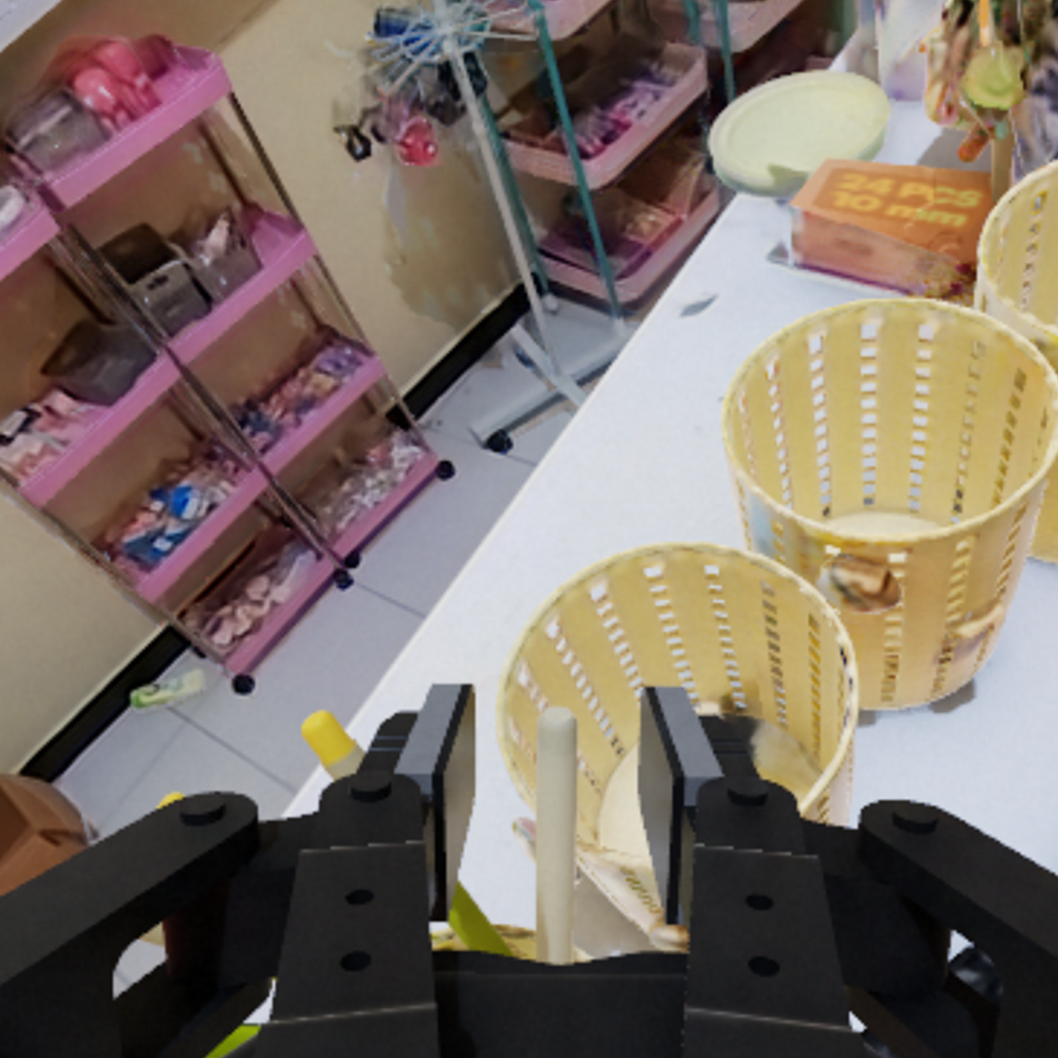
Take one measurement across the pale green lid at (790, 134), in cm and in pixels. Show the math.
True size ≈ 8.9 cm
Opposite edges: (716, 169), (883, 91)
Size in the image = √((883 - 716)² + (169 - 91)²) = 184 px
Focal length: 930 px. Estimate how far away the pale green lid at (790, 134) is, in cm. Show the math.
Depth = focal length · true size / size in the image = 930 · 8.9 / 184 = 45.0 cm
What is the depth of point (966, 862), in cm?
9.8
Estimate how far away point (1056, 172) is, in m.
0.270
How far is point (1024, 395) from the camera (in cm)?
24.7
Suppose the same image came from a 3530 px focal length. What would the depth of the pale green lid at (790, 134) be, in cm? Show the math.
Depth = focal length · true size / size in the image = 3530 · 8.9 / 184 = 170.7 cm
